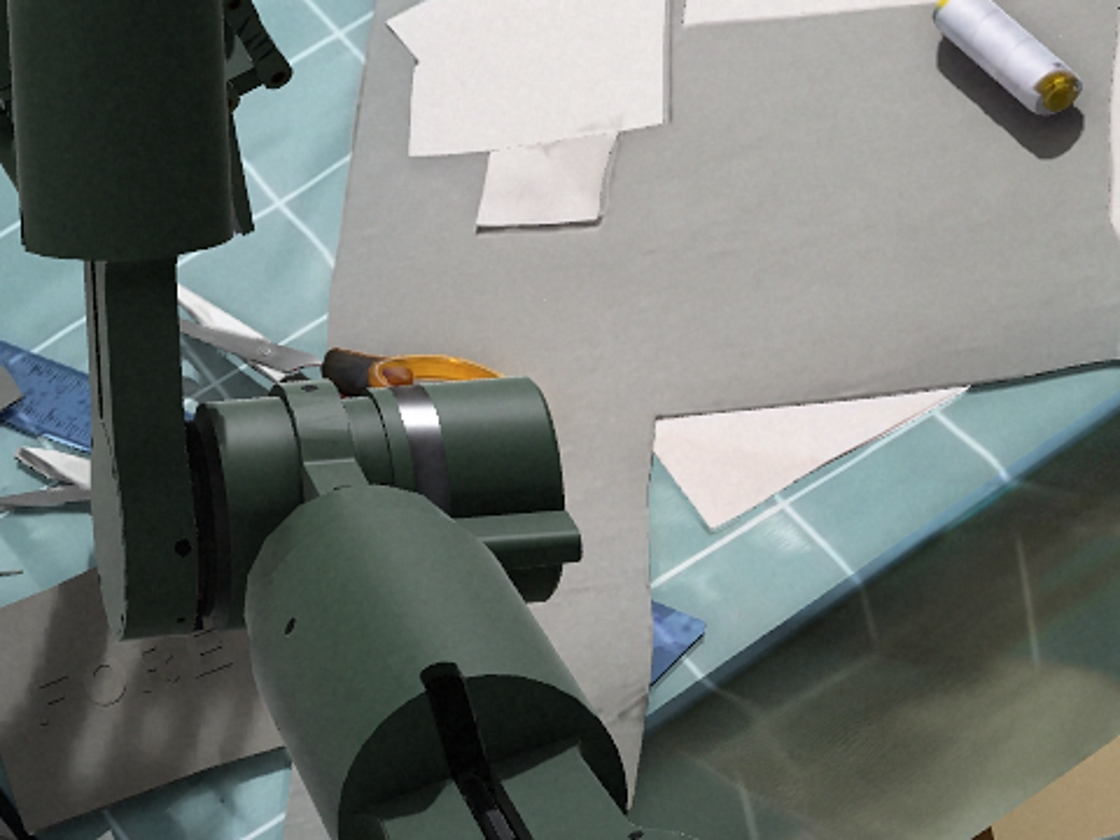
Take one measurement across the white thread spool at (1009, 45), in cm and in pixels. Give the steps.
Physical size ~ 2.1 cm
Opposite edges: (986, 72), (1024, 29)
Size in the image = sqrt((1024 - 986)**2 + (72 - 29)**2) = 57 px
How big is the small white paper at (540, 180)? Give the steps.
Physical size ~ 4.3 cm
Opposite edges: (485, 183), (601, 177)
Size in the image = sqrt((601 - 485)**2 + (183 - 177)**2) = 116 px
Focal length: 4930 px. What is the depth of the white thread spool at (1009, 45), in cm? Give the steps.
Distance from the camera = focal length * physical size / size in the image = 4930 * 2.1 / 57 = 181.6 cm
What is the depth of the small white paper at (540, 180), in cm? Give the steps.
Distance from the camera = focal length * physical size / size in the image = 4930 * 4.3 / 116 = 182.8 cm
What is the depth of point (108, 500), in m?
1.456
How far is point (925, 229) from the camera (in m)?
1.717
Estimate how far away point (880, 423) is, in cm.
166.5
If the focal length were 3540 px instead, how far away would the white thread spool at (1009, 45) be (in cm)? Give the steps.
Distance from the camera = focal length * physical size / size in the image = 3540 * 2.1 / 57 = 130.4 cm
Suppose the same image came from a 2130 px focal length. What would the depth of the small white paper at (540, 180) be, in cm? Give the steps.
Distance from the camera = focal length * physical size / size in the image = 2130 * 4.3 / 116 = 79.0 cm
